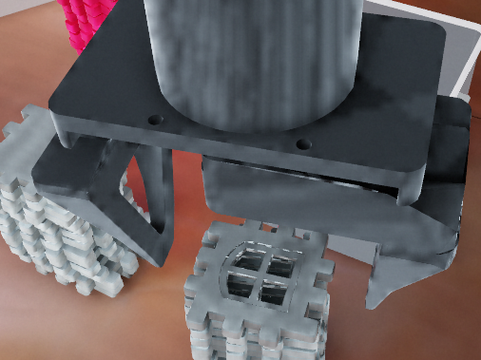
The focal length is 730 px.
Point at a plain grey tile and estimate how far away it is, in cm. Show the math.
Pixel: (63, 271)
Edges: (53, 268), (100, 268)
Size in the image = 100 - 53 = 47 px
Actual size ~ 2.3 cm
Distance from the camera = focal length * actual size / size in the image = 730 * 2.3 / 47 = 35.7 cm
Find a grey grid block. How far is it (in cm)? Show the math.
Pixel: (305, 290)
Edges: (197, 266), (326, 297)
Size in the image = sqrt((326 - 197)**2 + (297 - 266)**2) = 133 px
Actual size ~ 5.4 cm
Distance from the camera = focal length * actual size / size in the image = 730 * 5.4 / 133 = 29.6 cm
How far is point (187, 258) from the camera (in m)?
0.403
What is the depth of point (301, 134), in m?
0.188
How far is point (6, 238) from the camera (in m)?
0.367
